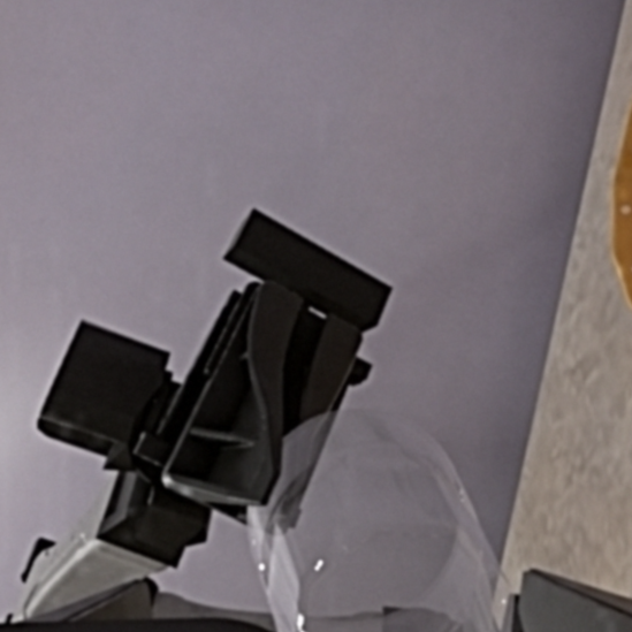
estimated depth of the spot at (490, 534)	91 cm
the clear cup near (396, 510) distance from viewpoint	21 cm
depth at the spot at (486, 185)	82 cm
dist the clear cup near (396, 510) to the spot at (368, 66)	67 cm
